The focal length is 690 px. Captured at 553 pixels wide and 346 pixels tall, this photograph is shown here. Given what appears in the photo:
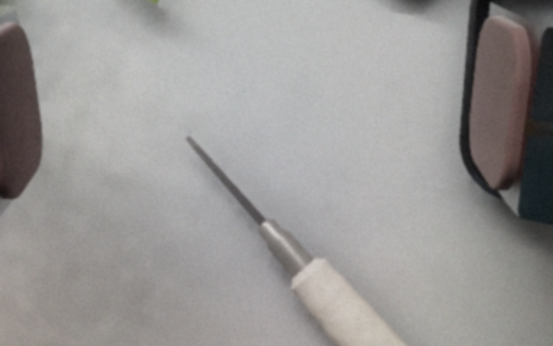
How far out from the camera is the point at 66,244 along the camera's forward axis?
0.187m

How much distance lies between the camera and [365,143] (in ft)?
0.576

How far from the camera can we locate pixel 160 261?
184 millimetres

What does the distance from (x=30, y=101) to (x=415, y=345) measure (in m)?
0.109

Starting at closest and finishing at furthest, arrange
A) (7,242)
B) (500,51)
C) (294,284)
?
(500,51), (294,284), (7,242)

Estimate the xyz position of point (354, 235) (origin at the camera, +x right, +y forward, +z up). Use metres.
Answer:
(0.020, 0.176, -0.016)

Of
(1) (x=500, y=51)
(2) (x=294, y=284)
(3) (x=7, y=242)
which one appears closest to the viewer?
(1) (x=500, y=51)

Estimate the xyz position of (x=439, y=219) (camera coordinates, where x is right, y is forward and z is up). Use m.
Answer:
(0.041, 0.173, -0.012)

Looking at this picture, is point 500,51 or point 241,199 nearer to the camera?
point 500,51

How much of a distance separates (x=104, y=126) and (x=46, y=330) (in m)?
0.059

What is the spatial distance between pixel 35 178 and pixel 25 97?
0.058 metres

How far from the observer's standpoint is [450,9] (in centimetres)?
17.3

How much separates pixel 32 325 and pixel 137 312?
0.031 m

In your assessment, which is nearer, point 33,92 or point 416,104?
point 33,92

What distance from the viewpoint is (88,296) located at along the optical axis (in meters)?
0.186

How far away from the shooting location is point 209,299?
182 mm

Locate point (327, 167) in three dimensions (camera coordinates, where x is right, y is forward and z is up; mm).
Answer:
(13, 177, 1)

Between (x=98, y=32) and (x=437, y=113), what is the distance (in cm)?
9.1

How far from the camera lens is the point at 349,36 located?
0.577ft

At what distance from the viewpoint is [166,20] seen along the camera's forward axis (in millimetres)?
183

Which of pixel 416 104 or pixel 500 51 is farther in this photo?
pixel 416 104

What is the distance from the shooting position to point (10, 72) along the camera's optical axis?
12.7cm
